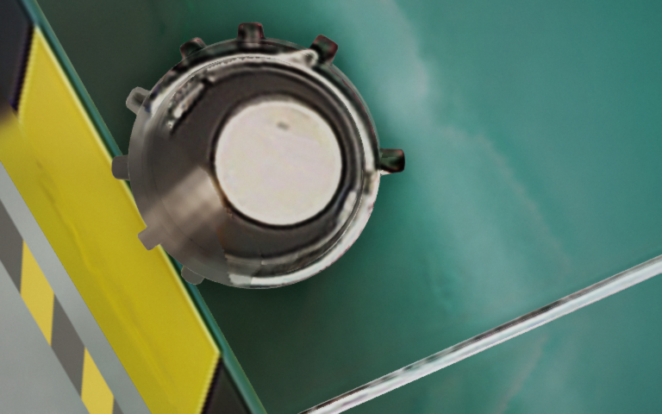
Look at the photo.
If you stretched a string from the silver watch case at pixel x=271, y=115 straight to the surface at x=278, y=249, how long would it be?
Answer: 2.7 centimeters.
Compute the depth of the silver watch case at pixel x=271, y=115 in camera coordinates.
(1) 6.4 centimeters (2) 67.2 centimeters (3) 30.7 centimeters (4) 14.0 centimeters
Answer: 4
The surface at x=258, y=38 to the surface at x=203, y=130, how far?
Answer: 2.2 centimeters.
Need depth of the surface at x=153, y=90 from the camera.
(1) 13.3 centimeters (2) 27.3 centimeters
Answer: 1
So how far away from us is the surface at x=359, y=109 in this picture?
(1) 13.3 centimeters (2) 8.7 centimeters
Answer: 1
Distance of the surface at x=153, y=90 relative to the surface at x=547, y=306?
(1) 4.1 centimeters (2) 19.3 centimeters (3) 8.9 centimeters
Answer: 3
What depth would a depth sensor at the camera report for the surface at x=296, y=244?
(1) 14.6 centimeters (2) 22.8 centimeters
Answer: 1
How long would a straight line from the surface at x=296, y=244 to the surface at x=359, y=109 be?
(1) 1.6 centimeters (2) 0.9 centimeters (3) 3.1 centimeters (4) 5.9 centimeters
Answer: 3
